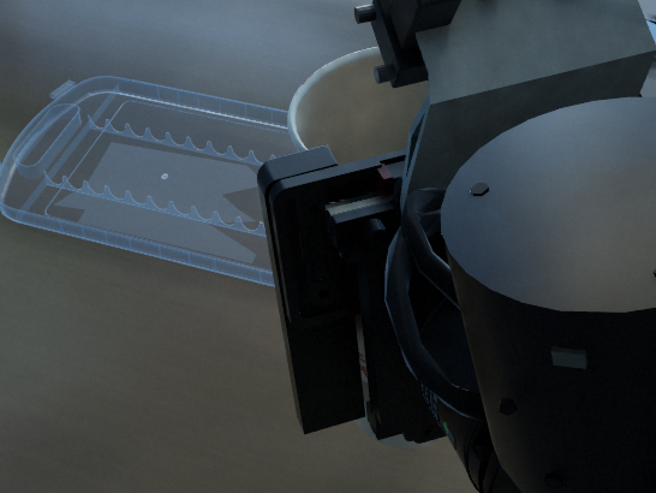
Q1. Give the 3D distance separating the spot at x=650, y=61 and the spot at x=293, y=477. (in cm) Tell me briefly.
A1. Looks like 29.4 cm.

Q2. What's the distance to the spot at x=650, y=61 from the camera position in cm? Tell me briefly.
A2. Its depth is about 23.9 cm.

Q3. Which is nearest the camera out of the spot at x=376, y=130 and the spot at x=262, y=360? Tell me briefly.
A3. Going with the spot at x=376, y=130.

